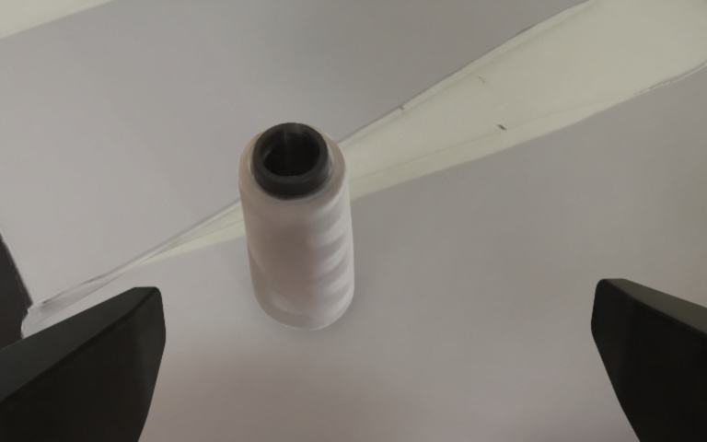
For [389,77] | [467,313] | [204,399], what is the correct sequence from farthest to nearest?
[389,77] > [467,313] > [204,399]

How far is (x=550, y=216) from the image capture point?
0.376 metres

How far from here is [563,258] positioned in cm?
36.1

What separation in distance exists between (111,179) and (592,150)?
29.3cm

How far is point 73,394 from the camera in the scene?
7.7 centimetres

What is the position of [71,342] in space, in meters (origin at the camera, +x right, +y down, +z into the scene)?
(-0.035, 0.015, 0.080)

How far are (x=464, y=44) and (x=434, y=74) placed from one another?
37 millimetres

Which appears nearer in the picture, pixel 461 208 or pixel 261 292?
pixel 261 292

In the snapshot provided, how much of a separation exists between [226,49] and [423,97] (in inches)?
5.45

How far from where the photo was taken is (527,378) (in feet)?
1.057

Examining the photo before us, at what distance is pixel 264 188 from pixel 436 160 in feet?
0.556

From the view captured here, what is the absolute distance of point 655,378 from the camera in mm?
91

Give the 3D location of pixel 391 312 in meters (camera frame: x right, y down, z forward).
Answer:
(0.020, 0.048, 0.340)

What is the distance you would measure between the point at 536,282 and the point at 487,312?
34mm

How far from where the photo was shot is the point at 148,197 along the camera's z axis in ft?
1.228

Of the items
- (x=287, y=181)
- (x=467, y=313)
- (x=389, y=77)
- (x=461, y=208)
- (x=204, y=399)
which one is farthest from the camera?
(x=389, y=77)

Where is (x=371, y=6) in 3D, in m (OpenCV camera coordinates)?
(0.013, -0.155, 0.469)

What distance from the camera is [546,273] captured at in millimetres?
355

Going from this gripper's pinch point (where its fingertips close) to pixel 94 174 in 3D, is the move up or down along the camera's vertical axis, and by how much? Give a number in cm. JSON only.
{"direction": "up", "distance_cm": 4.3}

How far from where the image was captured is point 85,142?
39.3 cm

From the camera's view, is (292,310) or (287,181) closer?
(287,181)

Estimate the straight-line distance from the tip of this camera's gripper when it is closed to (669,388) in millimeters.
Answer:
45

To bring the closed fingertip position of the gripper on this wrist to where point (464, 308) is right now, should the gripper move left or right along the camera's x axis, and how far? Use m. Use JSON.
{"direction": "right", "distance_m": 0.054}

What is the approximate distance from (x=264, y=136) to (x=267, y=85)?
180 mm

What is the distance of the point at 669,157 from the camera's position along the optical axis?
0.403 meters

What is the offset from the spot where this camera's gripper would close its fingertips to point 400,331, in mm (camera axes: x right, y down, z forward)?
(20, 41, 224)

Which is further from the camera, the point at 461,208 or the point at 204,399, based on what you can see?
the point at 461,208
